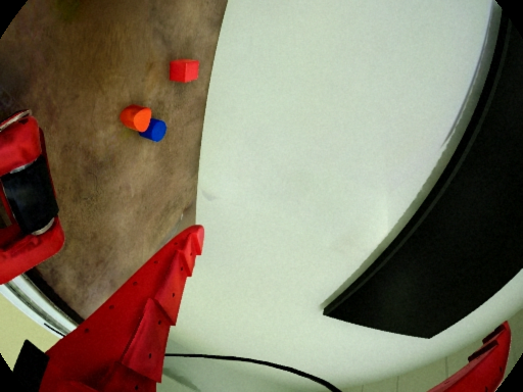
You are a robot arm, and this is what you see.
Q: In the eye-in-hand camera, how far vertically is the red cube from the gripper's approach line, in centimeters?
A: 7.9 centimetres up.
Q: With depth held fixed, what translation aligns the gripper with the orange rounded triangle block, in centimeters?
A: 16.8 centimetres left and 2.2 centimetres up.
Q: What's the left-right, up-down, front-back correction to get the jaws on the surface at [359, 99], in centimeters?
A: 21.5 centimetres right, 2.9 centimetres up and 36.9 centimetres forward.
